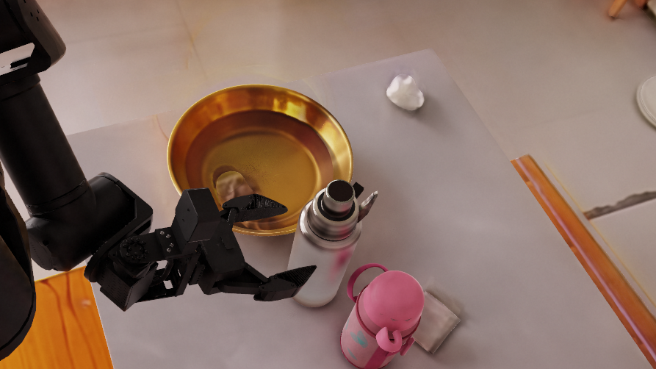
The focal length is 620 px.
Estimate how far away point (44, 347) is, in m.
1.23
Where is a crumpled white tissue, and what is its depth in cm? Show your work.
Location: (409, 93)
Endpoints: (393, 80), (419, 107)
Apparent span = √((419 - 393)² + (107 - 80)²) = 37 px
Physical span ≈ 7.4 cm
Distance = focal length × physical span / apparent span = 620 × 7.4 / 37 = 124.0 cm
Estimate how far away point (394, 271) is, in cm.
81.5
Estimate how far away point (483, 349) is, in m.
0.98
